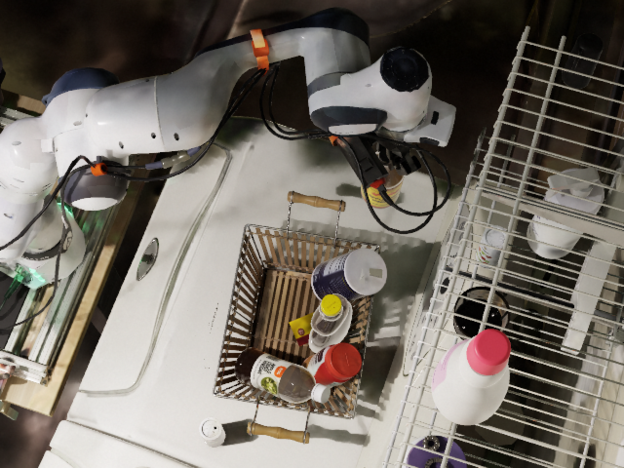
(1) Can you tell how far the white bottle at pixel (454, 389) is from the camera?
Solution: 1.36m
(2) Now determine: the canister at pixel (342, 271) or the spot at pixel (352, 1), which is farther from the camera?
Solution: the spot at pixel (352, 1)
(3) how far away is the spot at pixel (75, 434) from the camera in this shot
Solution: 2.19m
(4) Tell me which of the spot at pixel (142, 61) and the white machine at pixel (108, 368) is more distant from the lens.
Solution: the spot at pixel (142, 61)
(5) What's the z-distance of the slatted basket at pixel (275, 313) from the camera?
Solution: 2.20m
